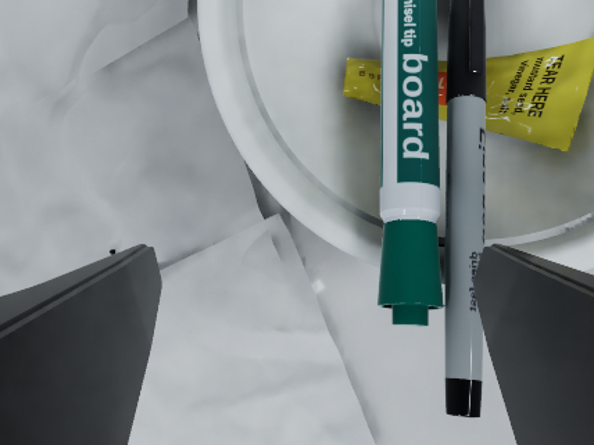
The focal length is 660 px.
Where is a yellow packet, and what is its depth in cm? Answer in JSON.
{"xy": [550, 88], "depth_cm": 21.1}
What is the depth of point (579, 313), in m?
0.079
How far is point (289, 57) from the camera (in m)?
0.224
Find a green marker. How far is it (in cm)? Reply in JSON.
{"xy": [410, 71], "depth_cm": 19.3}
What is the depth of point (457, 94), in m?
0.194
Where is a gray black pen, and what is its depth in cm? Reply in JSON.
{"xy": [468, 351], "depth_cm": 17.2}
